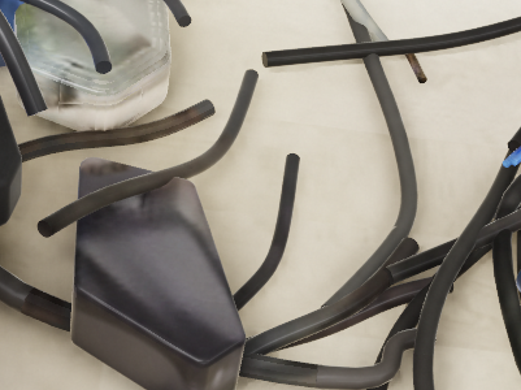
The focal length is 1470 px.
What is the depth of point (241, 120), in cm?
48.6
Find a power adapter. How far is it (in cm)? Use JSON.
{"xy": [170, 312], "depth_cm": 40.2}
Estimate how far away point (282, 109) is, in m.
0.509
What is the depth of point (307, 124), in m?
0.506
